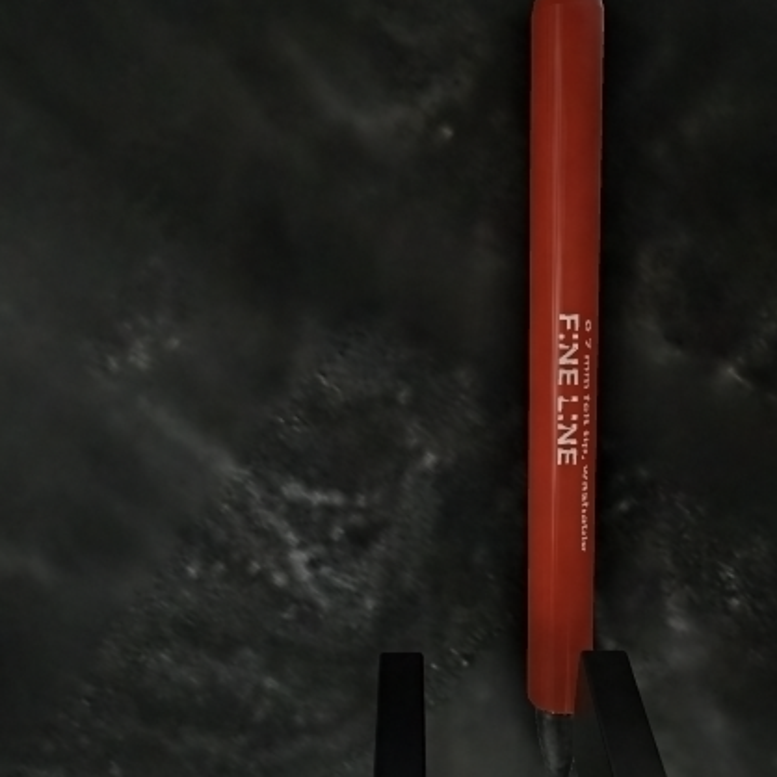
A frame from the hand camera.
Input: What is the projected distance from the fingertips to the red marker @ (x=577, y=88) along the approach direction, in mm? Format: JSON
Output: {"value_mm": 40}
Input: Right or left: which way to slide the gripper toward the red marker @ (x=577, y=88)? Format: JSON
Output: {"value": "right"}
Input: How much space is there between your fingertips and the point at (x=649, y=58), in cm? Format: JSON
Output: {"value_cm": 11.4}
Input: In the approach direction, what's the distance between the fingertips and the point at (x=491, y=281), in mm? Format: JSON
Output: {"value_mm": 42}
